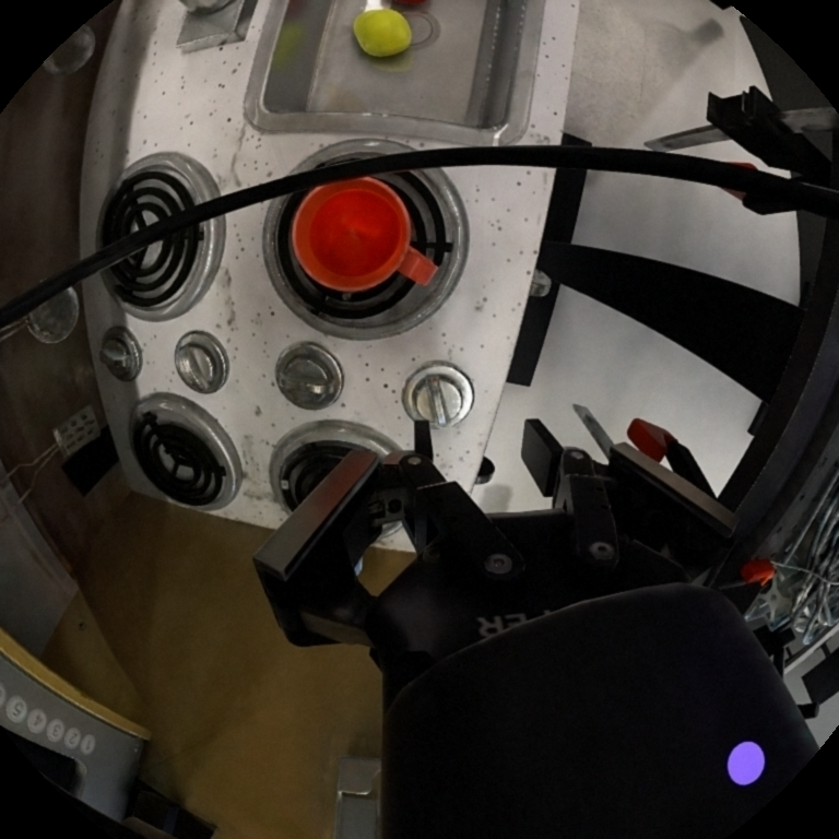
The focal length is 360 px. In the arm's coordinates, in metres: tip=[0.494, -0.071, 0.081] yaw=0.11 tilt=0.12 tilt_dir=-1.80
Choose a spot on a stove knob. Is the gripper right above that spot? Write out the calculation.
Stove knob: at (437, 397)
Where the gripper would land: (459, 364)
Offset right in the image ≈ -0.017 m
Offset up in the image ≈ -0.015 m
Image right, in the arm's axes = (cos(yaw), sin(yaw)) = (cos(0.11), sin(0.11)) = (0.994, 0.110)
Image up, in the arm's axes = (-sin(yaw), cos(yaw)) = (-0.110, 0.994)
Move = offset right × image right + offset up × image up = -0.017 × (0.994, 0.110) + (-0.015) × (-0.110, 0.994) = (-0.015, -0.017) m
New position = tip + move = (0.494, -0.071) + (-0.015, -0.017) = (0.479, -0.088) m
Distance to move = √((-0.015)² + (-0.017)²) = 0.023 m
Lined up (within 0.02 m)? 0.023 ≥ 0.02, so no
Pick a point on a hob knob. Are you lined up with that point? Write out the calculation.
Hob knob: at (304, 377)
Where the gripper would land: (459, 364)
Offset right in the image ≈ -0.109 m
Offset up in the image ≈ -0.003 m
Image right, in the arm's axes = (cos(yaw), sin(yaw)) = (cos(0.11), sin(0.11)) = (0.994, 0.110)
Image up, in the arm's axes = (-sin(yaw), cos(yaw)) = (-0.110, 0.994)
Move = offset right × image right + offset up × image up = -0.109 × (0.994, 0.110) + (-0.003) × (-0.110, 0.994) = (-0.108, -0.015) m
New position = tip + move = (0.494, -0.071) + (-0.108, -0.015) = (0.386, -0.086) m
Distance to move = √((-0.108)² + (-0.015)²) = 0.109 m
Lined up (within 0.02 m)? 0.109 ≥ 0.02, so no
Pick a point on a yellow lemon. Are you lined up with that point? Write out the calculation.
Yellow lemon: at (382, 34)
Where the gripper would land: (459, 364)
Offset right in the image ≈ -0.054 m
Offset up in the image ≈ 0.258 m
Image right, in the arm's axes = (cos(yaw), sin(yaw)) = (cos(0.11), sin(0.11)) = (0.994, 0.110)
Image up, in the arm's axes = (-sin(yaw), cos(yaw)) = (-0.110, 0.994)
Move = offset right × image right + offset up × image up = -0.054 × (0.994, 0.110) + 0.258 × (-0.110, 0.994) = (-0.082, 0.251) m
New position = tip + move = (0.494, -0.071) + (-0.082, 0.251) = (0.412, 0.180) m
Distance to move = √((-0.082)² + 0.251²) = 0.264 m
Lined up (within 0.02 m)? 0.264 ≥ 0.02, so no
